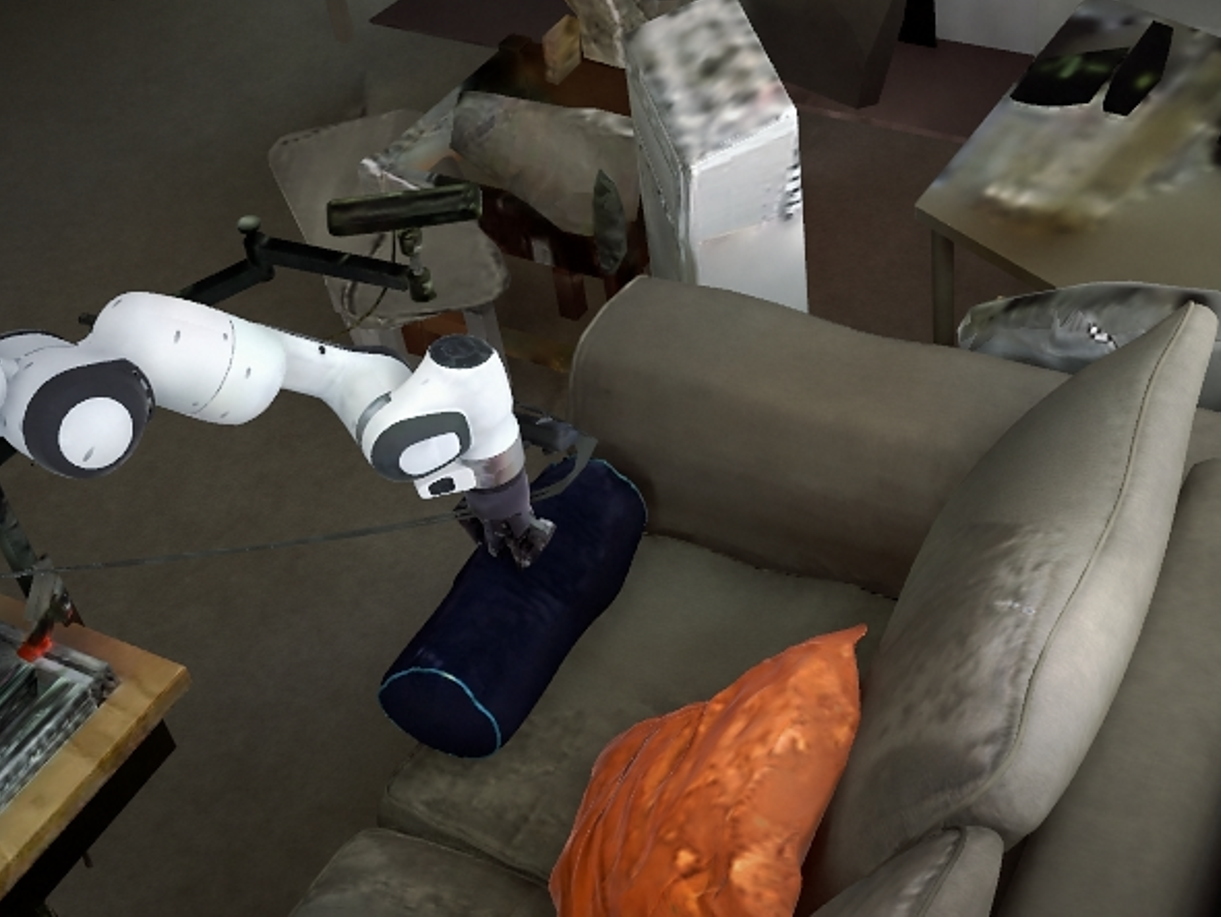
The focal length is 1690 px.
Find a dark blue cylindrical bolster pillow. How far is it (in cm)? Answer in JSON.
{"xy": [464, 704], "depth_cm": 197.3}
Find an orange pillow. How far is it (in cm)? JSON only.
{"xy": [690, 779], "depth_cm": 172.8}
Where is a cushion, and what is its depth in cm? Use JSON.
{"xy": [1056, 632], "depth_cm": 157.2}
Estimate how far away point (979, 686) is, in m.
1.55
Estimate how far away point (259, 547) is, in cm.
182.3
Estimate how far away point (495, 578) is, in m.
2.07
